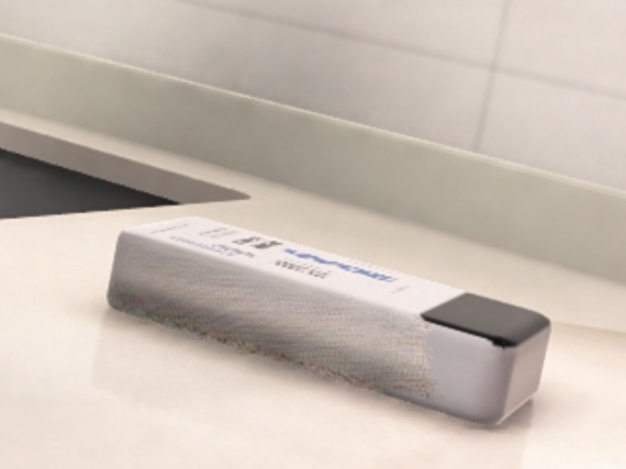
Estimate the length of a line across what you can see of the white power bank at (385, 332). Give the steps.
Physical size ≈ 15.1 cm
Edge pixels: (114, 255), (540, 377)
Apparent size = √((540 - 114)² + (377 - 255)²) = 443 px
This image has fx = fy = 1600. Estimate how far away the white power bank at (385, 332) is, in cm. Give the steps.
Depth = focal length · physical size / apparent size = 1600 · 15.1 / 443 = 54.5 cm
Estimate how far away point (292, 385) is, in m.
0.517
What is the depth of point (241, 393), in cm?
49.7
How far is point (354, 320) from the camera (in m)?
0.526
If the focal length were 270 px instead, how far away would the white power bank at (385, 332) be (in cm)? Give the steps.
Depth = focal length · physical size / apparent size = 270 · 15.1 / 443 = 9.2 cm
